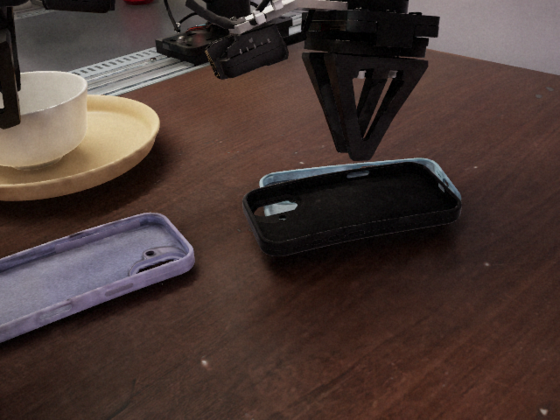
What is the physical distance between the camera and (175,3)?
3.705ft

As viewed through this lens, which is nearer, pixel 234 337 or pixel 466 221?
pixel 234 337

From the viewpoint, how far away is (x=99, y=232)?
1.449 feet

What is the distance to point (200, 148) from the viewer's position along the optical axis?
58.1 centimetres

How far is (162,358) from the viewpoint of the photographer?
1.124 ft

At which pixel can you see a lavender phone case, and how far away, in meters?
[87,283], 0.397 meters

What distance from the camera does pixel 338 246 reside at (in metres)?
0.43

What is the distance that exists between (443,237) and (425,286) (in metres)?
0.06

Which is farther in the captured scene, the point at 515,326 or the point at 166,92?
the point at 166,92

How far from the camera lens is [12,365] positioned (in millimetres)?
343

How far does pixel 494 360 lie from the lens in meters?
0.33

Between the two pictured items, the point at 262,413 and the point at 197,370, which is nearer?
the point at 262,413

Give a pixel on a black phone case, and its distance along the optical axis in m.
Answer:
[392,191], 0.463 m

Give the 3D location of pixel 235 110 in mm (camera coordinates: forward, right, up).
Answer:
(660, -49, 109)

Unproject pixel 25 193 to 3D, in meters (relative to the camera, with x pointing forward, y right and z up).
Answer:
(0.474, -0.201, 0.013)

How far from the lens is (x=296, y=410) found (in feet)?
1.01

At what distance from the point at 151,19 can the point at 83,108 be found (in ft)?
1.81

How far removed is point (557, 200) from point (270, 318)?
10.17 inches

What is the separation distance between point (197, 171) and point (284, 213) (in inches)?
5.14
